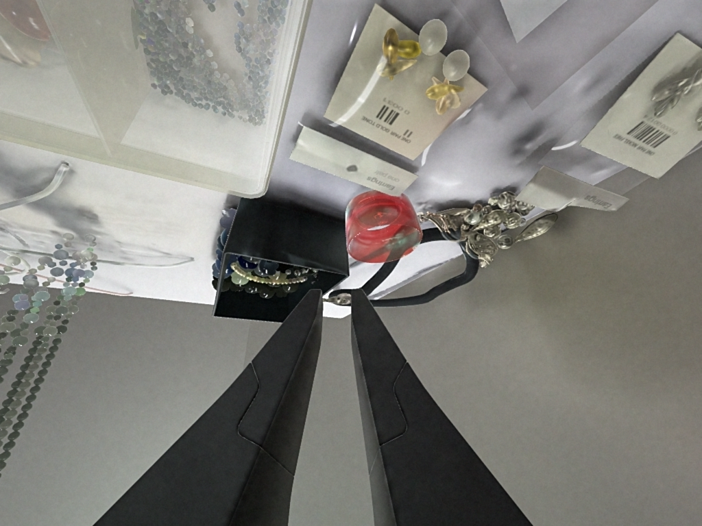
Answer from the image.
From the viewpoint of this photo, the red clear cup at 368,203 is 0.142 metres away.
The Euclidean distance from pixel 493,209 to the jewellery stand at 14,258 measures 0.274 metres.
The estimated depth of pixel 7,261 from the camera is 0.140 metres.
